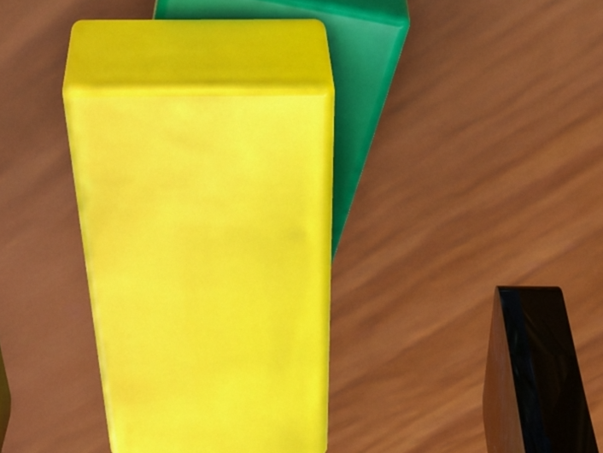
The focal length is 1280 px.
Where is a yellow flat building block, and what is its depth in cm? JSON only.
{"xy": [202, 115], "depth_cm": 13.6}
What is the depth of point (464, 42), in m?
0.185
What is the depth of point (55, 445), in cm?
23.7
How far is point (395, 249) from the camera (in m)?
0.209
